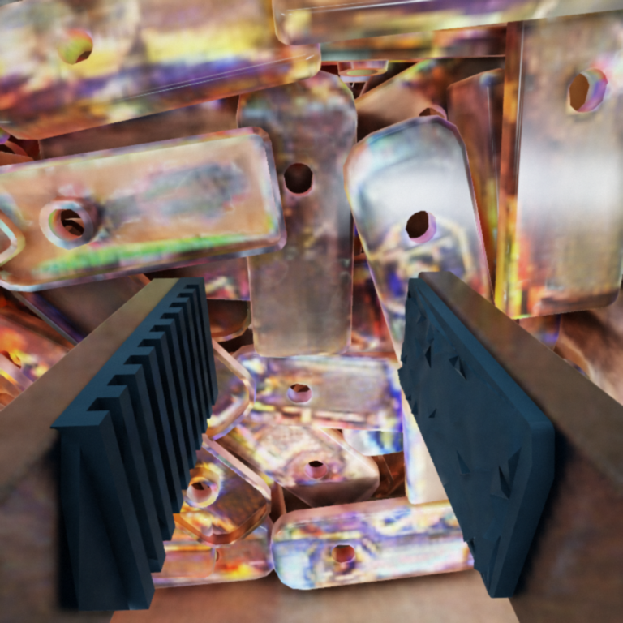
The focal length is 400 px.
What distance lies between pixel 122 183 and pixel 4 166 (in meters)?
0.020

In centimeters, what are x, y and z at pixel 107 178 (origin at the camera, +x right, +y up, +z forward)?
(-4.0, 2.6, 7.9)

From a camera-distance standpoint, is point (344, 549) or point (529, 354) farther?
point (344, 549)

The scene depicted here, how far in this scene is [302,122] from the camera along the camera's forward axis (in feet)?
0.260

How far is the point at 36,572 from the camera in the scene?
0.099 feet

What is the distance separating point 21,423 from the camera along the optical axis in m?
0.034

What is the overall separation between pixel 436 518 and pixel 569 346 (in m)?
0.058

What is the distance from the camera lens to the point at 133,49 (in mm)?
70

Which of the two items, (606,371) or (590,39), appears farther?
(606,371)

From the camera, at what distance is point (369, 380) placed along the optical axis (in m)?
0.106

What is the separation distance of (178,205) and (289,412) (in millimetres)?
61

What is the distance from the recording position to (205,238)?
85 mm

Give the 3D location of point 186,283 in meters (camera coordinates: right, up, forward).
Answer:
(-0.021, 0.005, 0.067)

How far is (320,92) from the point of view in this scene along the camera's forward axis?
0.077m

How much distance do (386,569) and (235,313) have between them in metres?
0.084

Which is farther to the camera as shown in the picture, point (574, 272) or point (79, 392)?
point (574, 272)

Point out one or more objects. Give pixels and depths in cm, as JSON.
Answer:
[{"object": "shiny strip", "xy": [401, 537], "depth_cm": 11.1}]

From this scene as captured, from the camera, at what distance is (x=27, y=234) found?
0.082m
